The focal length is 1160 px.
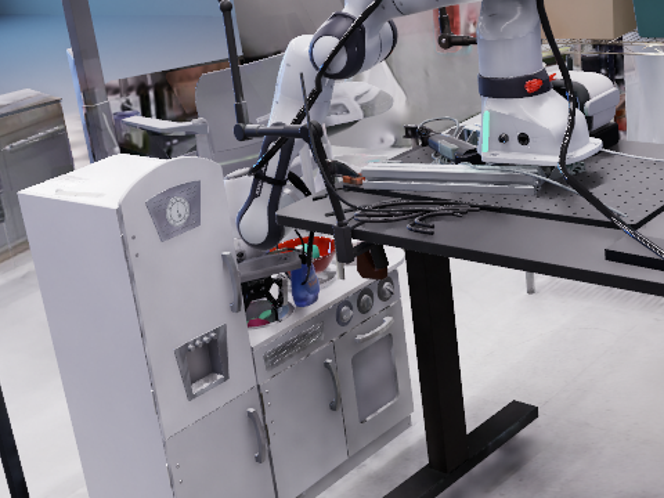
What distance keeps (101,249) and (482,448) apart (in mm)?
963

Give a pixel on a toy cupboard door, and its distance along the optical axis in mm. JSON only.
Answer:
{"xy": [318, 421], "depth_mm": 2532}

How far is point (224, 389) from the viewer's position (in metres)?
2.29

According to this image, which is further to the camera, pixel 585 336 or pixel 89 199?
pixel 585 336

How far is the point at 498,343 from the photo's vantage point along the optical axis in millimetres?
3193

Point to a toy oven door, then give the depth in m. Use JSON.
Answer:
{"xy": [385, 383], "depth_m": 2.710}

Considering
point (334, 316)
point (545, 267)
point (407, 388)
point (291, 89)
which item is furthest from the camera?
point (407, 388)

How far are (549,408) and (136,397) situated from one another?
1.10 metres

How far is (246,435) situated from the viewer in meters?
2.36

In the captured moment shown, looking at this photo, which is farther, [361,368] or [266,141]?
[361,368]

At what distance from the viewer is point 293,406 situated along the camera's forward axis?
8.067 ft

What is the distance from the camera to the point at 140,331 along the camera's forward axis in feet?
6.94

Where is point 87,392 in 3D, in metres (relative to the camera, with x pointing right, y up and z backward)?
(-0.487, -0.286, -2.308)

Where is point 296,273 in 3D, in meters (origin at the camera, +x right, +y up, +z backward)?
(-0.075, -0.052, -2.465)

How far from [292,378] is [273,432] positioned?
11.9 centimetres

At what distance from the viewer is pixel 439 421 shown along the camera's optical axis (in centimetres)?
241.4

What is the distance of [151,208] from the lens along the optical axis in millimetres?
2077

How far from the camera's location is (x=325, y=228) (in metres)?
2.04

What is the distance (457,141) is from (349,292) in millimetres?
500

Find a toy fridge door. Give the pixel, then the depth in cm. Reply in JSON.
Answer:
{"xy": [206, 364], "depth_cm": 228.4}
